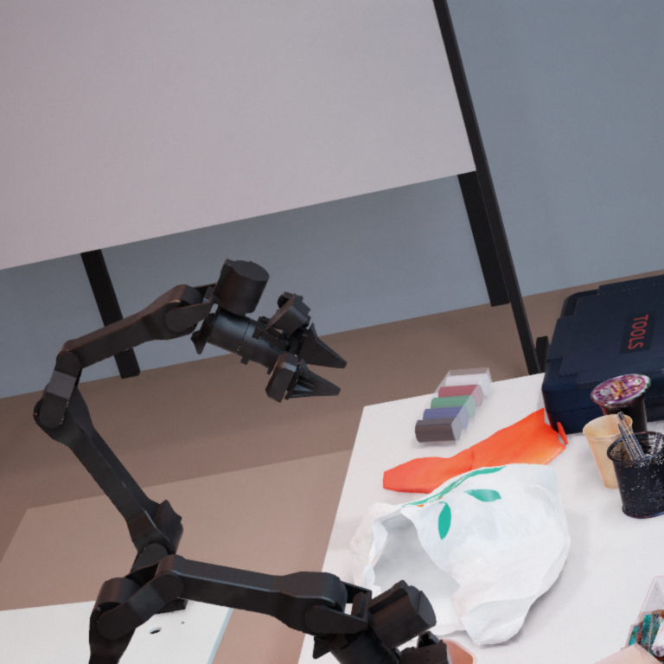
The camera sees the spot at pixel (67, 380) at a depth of 3.39 meters.
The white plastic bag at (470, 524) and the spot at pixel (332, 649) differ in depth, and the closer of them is the spot at pixel (332, 649).
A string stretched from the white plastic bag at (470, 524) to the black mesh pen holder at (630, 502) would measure 0.26 meters.
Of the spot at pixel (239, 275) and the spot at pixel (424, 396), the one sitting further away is the spot at pixel (424, 396).
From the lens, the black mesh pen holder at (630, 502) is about 3.40 meters away.
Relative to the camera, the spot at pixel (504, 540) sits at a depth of 3.29 meters.
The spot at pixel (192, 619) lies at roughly 3.49 meters from the camera.
